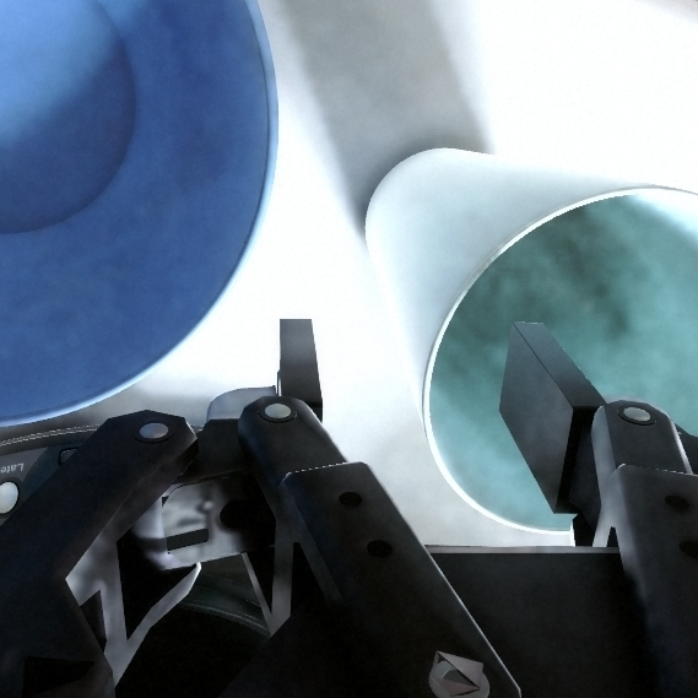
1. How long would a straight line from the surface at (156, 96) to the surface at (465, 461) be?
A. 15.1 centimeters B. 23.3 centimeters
A
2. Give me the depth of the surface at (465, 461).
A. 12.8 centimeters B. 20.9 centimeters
B
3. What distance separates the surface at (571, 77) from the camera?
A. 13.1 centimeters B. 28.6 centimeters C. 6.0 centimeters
B
